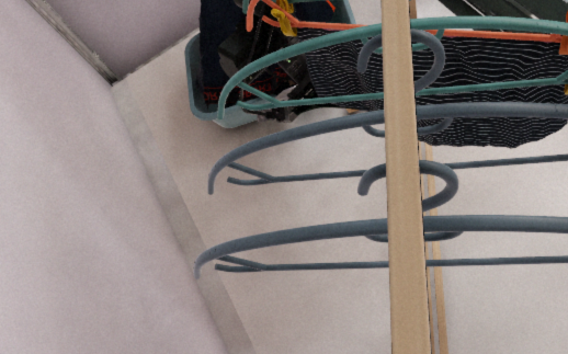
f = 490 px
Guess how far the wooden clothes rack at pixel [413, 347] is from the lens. 176 millimeters
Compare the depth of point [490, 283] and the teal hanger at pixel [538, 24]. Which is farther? point [490, 283]
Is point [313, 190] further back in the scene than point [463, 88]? yep
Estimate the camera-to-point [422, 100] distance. 534 millimeters
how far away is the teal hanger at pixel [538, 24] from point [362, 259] 525 millimeters
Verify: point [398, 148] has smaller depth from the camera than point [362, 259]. yep
